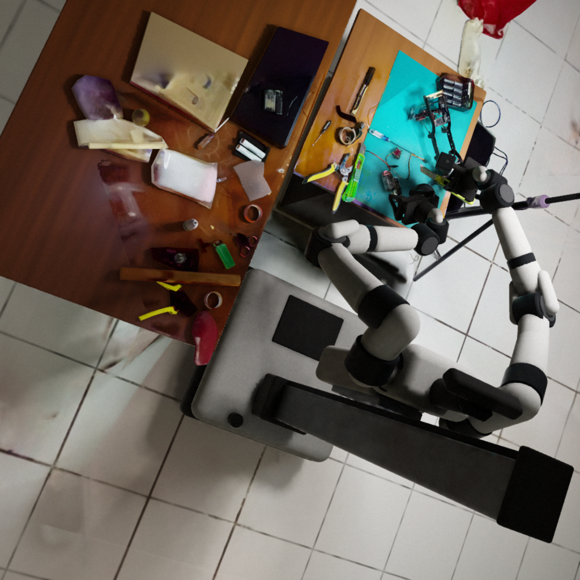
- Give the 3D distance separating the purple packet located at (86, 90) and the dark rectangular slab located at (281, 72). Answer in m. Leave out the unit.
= 0.49
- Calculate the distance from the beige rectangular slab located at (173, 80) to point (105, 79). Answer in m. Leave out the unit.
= 0.16
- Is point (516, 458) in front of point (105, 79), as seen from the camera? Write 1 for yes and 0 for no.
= 1
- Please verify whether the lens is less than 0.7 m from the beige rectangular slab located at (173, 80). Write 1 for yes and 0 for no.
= 0
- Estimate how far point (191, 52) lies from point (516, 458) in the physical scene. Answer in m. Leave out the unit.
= 1.19
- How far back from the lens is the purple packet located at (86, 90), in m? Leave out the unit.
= 1.54
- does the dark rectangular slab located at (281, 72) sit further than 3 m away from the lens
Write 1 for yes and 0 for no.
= 0
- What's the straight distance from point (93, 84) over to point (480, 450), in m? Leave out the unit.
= 1.15
